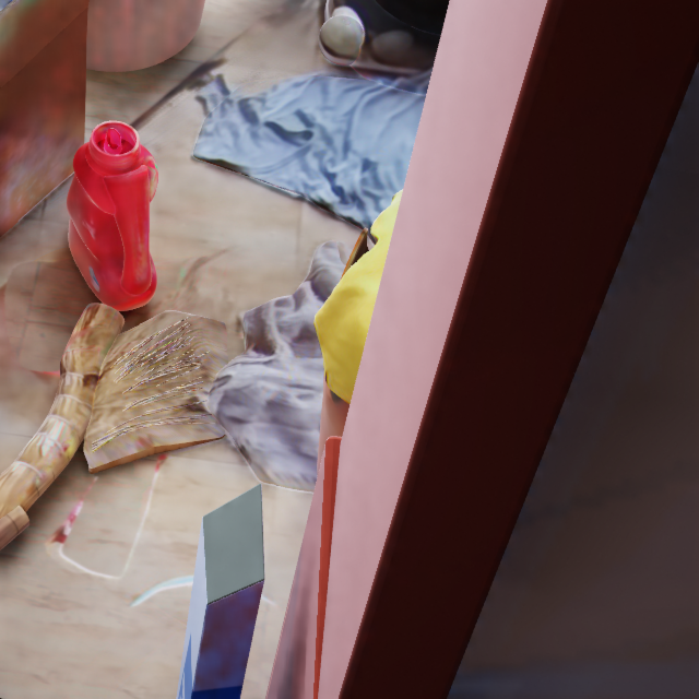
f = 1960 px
Q: how much further back is pixel (221, 11) compared to pixel (245, 354)
A: 2.3 feet B: 1.2 feet
A: B
Q: From the camera, how far is the red detergent jug at (128, 277)?
A: 7.0 feet B: 14.1 feet C: 28.5 feet
A: A
Q: So how far away from us is the straw hand broom at (177, 352) in this picture?
A: 2.4 feet B: 1.5 feet C: 7.0 feet D: 4.1 feet
A: C
Q: Need depth of pixel (166, 638) from the camera.
A: 1.5 feet B: 6.4 feet C: 3.1 feet
A: B
Q: Say the depth of pixel (80, 35).
A: 11.1 feet B: 7.0 feet
A: B
Q: Tell me: pixel (58, 436) or pixel (625, 577), which is nearer the camera?
A: pixel (625, 577) B: pixel (58, 436)
A: A
Q: How far does the camera sit from pixel (59, 189)?
A: 4.6 feet B: 2.9 feet C: 1.8 feet D: 7.5 feet
A: D
